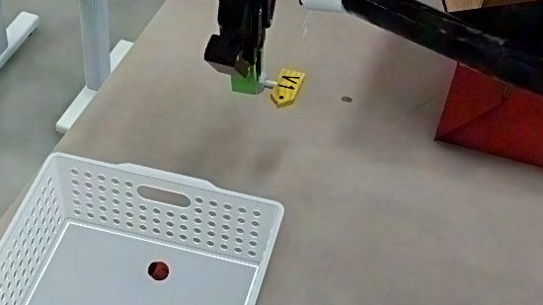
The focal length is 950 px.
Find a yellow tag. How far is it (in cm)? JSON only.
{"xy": [291, 88], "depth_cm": 86.6}
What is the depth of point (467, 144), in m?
0.935
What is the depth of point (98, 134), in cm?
95.6
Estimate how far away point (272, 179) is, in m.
0.915
